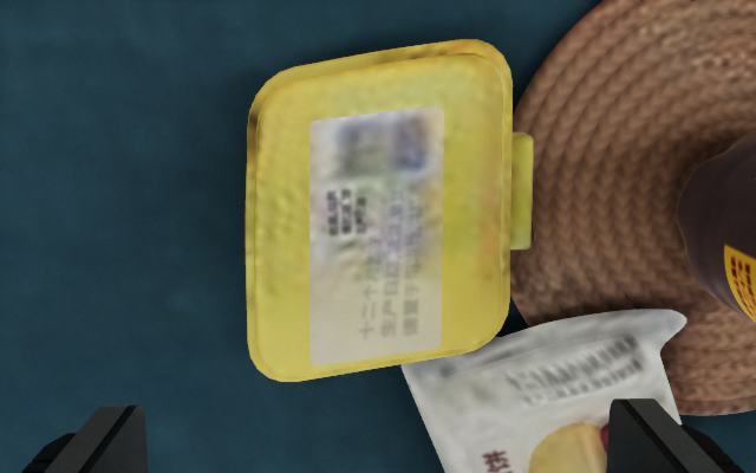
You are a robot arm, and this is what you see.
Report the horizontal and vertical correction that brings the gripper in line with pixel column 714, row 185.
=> right 10.1 centimetres, up 3.8 centimetres
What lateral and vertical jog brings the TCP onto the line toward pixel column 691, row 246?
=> right 9.8 centimetres, up 1.9 centimetres
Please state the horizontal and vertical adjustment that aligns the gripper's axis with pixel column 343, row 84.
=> left 0.8 centimetres, up 6.7 centimetres
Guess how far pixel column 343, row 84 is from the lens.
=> 21.8 centimetres
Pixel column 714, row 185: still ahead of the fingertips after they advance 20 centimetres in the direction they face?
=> no
